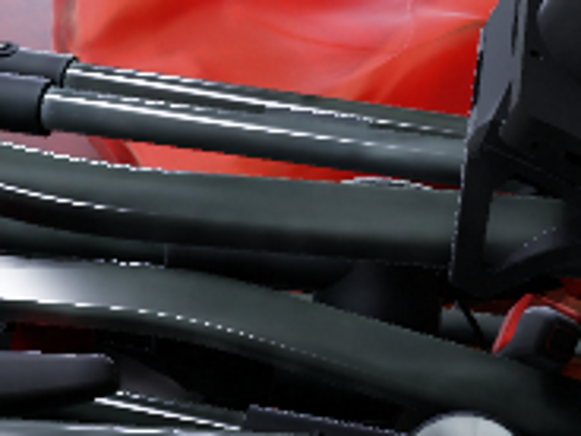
Input: Can you tell how far the spot at (93, 434) is from the camera?
Output: 600 millimetres.
Input: between the spot at (462, 83) and the spot at (307, 238) which is further from camera
Output: The spot at (462, 83).
Input: Distance of the spot at (462, 83) relative to the spot at (462, 424)?
Output: 680 millimetres.
Input: dist the spot at (352, 115) to the spot at (307, 238)?
Output: 81 millimetres.
Input: Under 1000 millimetres from the camera, the spot at (131, 405)? (yes/no)
Output: Yes.
Input: What is the depth value of the spot at (500, 232)?
Output: 590 millimetres.
